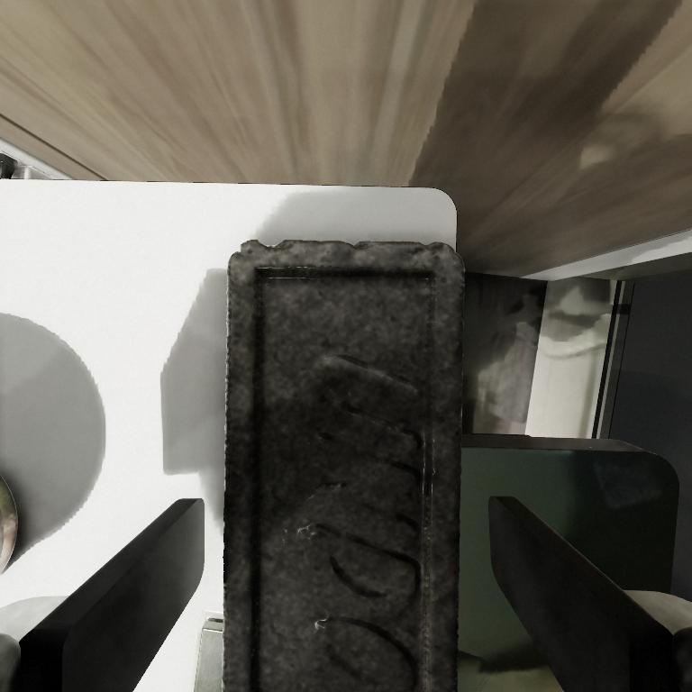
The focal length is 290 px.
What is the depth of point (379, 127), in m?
0.287
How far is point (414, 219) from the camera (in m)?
0.088
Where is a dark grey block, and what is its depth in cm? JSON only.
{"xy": [349, 614], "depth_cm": 6.1}
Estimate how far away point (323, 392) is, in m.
0.060
